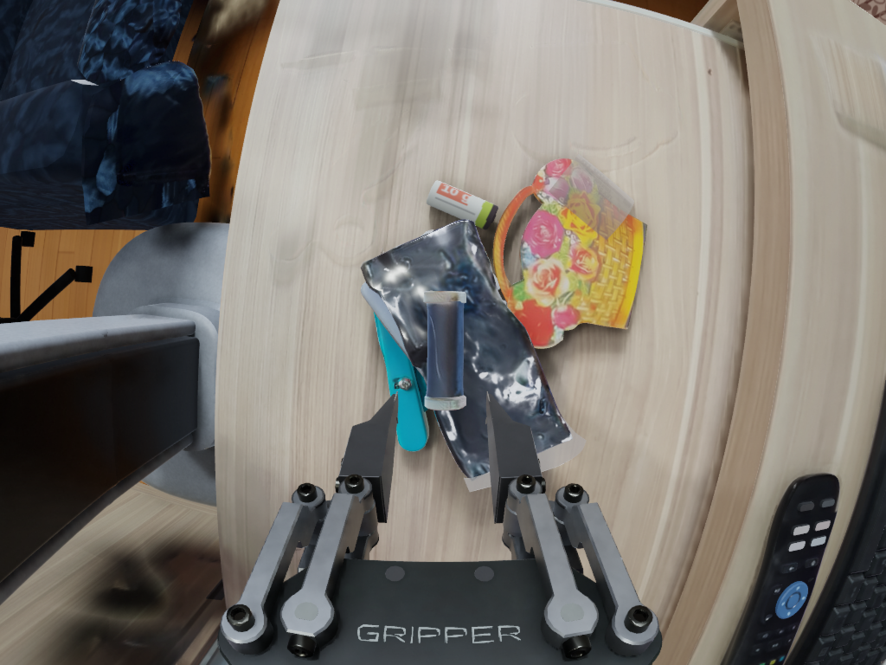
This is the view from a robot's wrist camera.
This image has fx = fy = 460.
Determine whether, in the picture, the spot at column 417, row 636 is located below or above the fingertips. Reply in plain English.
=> In the picture, the spot at column 417, row 636 is below the fingertips.
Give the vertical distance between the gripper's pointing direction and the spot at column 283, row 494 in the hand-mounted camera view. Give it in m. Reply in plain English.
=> In the gripper frame, the vertical correction needed to align with the spot at column 283, row 494 is 0.112 meters down.
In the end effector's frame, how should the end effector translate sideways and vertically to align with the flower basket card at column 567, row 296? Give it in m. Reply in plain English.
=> Aligning the claw with the flower basket card at column 567, row 296 in the gripper frame takes 0.072 meters to the right and 0.013 meters up.
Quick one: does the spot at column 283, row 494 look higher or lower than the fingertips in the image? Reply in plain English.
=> In the image, the spot at column 283, row 494 appears lower than the fingertips.
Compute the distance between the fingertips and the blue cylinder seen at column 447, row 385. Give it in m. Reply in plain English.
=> Measured at the fingertips, my distance to the blue cylinder seen at column 447, row 385 is 0.030 meters.
